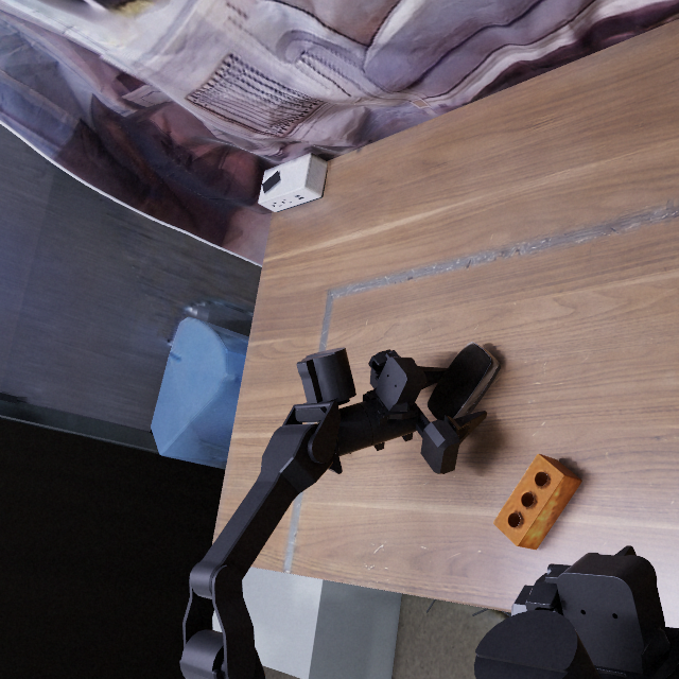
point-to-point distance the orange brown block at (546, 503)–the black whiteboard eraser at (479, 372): 20 centimetres
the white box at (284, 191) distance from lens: 148 centimetres
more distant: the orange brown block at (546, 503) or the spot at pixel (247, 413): the spot at pixel (247, 413)
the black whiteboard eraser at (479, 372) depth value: 104 centimetres
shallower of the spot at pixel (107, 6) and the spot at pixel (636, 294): the spot at pixel (636, 294)
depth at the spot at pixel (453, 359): 112 centimetres
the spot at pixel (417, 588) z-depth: 105 centimetres
